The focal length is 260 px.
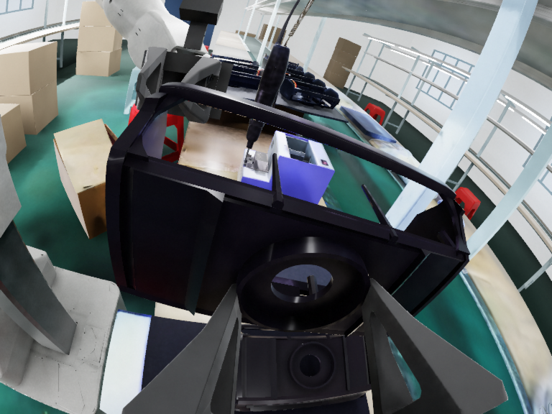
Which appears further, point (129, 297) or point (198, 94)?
point (129, 297)

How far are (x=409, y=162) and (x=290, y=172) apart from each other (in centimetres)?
78.8

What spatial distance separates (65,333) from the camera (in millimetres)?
522

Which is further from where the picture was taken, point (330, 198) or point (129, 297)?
point (129, 297)

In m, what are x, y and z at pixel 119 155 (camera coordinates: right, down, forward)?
(-0.055, -0.018, 0.077)

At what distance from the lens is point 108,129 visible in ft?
4.47

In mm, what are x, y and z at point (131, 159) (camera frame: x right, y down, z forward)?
(-52, -17, 81)

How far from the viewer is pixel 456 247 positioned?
0.12 metres

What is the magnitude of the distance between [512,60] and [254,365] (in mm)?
547

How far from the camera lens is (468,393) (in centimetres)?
4.0

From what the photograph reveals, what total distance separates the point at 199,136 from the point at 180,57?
53.3 centimetres

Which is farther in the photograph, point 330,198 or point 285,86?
point 285,86

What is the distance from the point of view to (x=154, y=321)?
0.31 meters

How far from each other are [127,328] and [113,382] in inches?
3.24

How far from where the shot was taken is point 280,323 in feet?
0.41

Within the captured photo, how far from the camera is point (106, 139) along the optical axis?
1250mm

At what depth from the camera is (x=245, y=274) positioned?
9.8 centimetres
